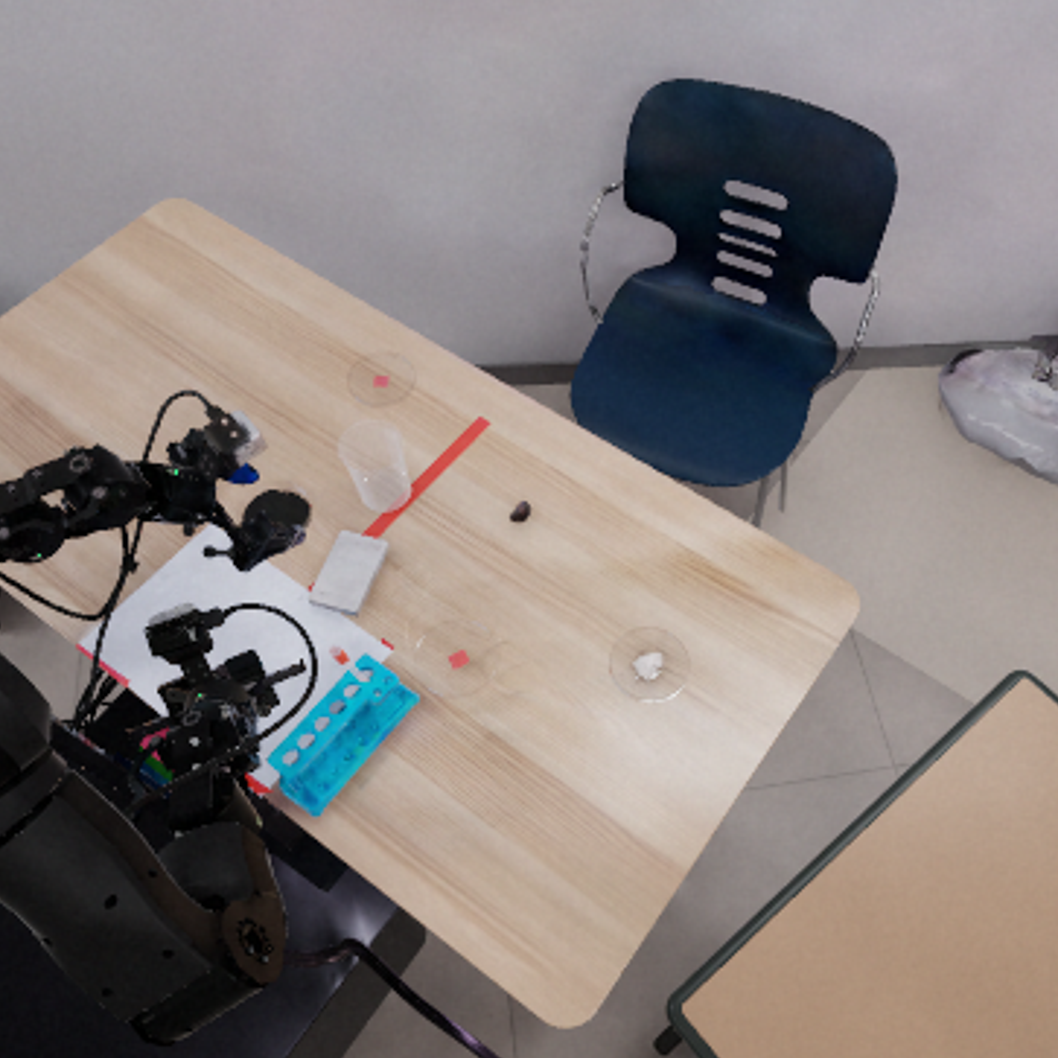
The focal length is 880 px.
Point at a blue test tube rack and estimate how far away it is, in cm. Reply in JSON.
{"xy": [333, 765], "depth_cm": 94.3}
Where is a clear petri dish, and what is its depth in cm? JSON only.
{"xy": [368, 377], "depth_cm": 120.2}
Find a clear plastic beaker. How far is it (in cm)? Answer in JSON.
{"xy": [392, 482], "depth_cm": 105.7}
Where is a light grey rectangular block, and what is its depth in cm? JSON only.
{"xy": [351, 563], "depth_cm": 105.8}
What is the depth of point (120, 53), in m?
1.423
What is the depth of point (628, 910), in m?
0.896
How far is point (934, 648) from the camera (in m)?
1.860
